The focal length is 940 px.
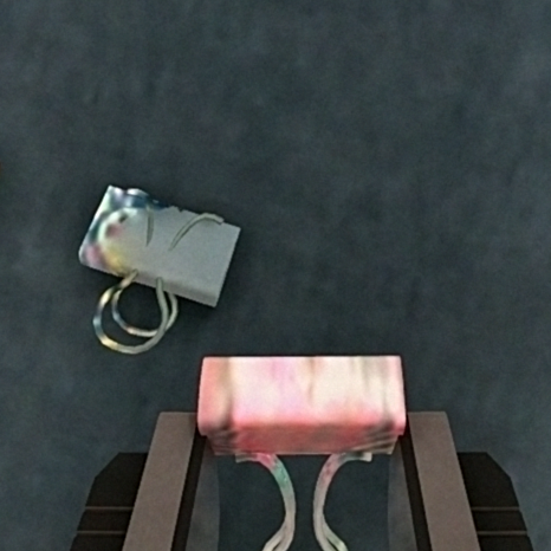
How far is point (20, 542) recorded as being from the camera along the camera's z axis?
18.4 cm

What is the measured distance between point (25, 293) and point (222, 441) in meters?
0.071

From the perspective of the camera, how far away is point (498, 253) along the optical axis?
0.173m

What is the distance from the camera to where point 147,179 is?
0.173m

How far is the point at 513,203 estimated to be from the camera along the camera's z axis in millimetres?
171

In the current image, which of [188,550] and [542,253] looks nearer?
[188,550]

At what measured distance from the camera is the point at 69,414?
7.10 inches

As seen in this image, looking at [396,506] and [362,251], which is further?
[362,251]

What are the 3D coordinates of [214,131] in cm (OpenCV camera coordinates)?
(-1.1, -2.6, 17.1)

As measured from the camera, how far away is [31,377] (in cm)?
17.9

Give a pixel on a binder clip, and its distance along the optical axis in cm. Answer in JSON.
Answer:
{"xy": [247, 403], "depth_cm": 11.5}

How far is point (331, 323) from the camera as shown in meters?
0.176

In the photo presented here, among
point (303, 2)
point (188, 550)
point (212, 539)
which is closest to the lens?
point (188, 550)

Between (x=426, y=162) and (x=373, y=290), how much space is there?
0.084ft

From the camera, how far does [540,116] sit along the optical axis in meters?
0.169

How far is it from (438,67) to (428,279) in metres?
0.039

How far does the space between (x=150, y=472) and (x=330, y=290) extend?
0.232ft

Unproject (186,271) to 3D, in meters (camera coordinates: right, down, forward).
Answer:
(-0.016, -0.001, 0.166)
